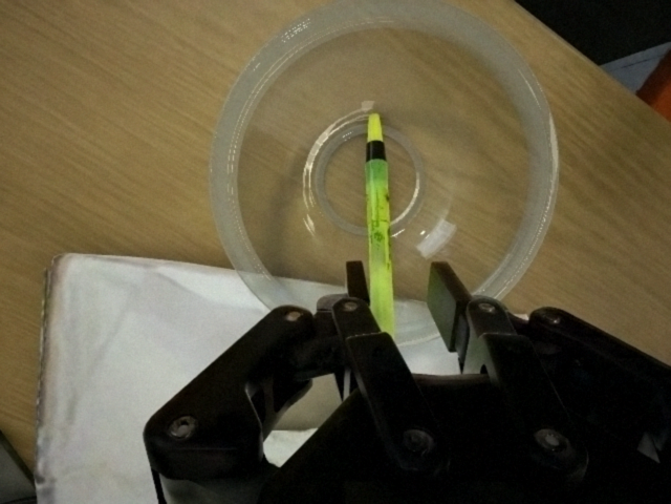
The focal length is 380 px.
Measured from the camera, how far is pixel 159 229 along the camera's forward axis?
27.4 centimetres

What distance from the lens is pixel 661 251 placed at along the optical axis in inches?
11.19

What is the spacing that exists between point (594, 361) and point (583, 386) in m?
0.016

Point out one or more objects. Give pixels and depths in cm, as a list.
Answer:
- yellow green highlighter pen (383, 268): 21.2 cm

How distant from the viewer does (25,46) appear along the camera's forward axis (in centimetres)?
24.5

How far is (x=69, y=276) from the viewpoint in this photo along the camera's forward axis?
0.237m

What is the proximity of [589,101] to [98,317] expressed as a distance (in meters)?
0.352

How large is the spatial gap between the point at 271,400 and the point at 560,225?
25.7 cm

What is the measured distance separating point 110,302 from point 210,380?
0.624 ft

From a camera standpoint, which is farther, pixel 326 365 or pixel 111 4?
pixel 111 4

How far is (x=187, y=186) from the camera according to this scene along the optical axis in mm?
268

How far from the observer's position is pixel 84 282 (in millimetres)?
239

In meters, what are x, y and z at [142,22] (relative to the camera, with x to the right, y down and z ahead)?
(-0.122, -0.145, 0.243)

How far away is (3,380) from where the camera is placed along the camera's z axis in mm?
301

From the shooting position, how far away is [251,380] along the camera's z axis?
0.312 ft

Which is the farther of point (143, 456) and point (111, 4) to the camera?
point (143, 456)

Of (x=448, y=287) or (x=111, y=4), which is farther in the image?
(x=111, y=4)

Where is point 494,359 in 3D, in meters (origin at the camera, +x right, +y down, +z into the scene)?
(0.039, 0.026, 0.095)
